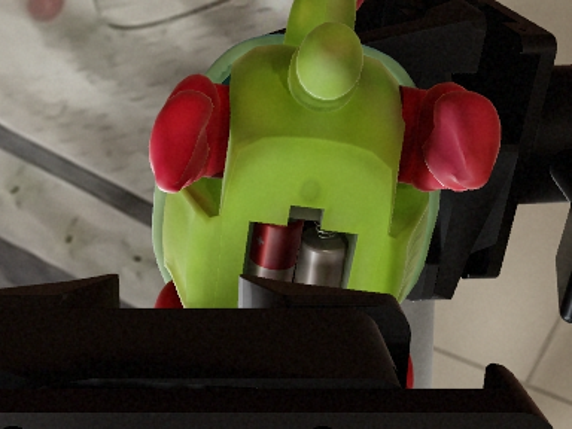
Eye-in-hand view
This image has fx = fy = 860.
Q1. What's the approach distance from the fingertips to pixel 362,192?
a. 4.6 cm
b. 2.2 cm
A1. b

Q2. how much to nudge the hand left or right for pixel 450,216
a. 10.2 cm to the left
b. 10.2 cm to the right
A2. b

Q3. How far across, left or right, is pixel 362,192 from the jaws?
a. 4.9 cm to the left
b. 4.9 cm to the right
A3. b

Q4. What's the approach distance from the fingertips to pixel 450,216?
a. 3.8 cm
b. 5.4 cm
c. 7.6 cm
d. 10.9 cm
A4. d

Q5. To have my jaws aim straight at pixel 362,192, which way in my camera view: up or down?
a. down
b. up
A5. b

Q6. Sideways move to line up with pixel 568,175, please.
a. 14.0 cm to the left
b. 14.0 cm to the right
A6. b

